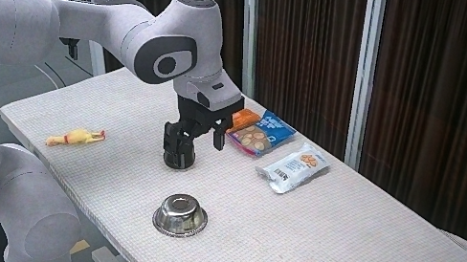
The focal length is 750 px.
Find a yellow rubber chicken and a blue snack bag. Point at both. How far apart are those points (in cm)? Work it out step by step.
Yellow rubber chicken: pixel (86, 138), depth ≈ 196.1 cm
Blue snack bag: pixel (268, 137), depth ≈ 202.3 cm
Gap across the image ≈ 47.1 cm
Depth gap = 202.3 - 196.1 = 6.2 cm
Straight-line distance = sqrt(gap across the image^2 + depth gap^2) = sqrt(47.1^2 + 6.2^2) = 47.5 cm
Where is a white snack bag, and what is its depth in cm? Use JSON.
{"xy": [283, 169], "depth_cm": 193.2}
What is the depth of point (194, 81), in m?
1.303
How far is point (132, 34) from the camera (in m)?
1.217
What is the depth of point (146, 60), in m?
1.204
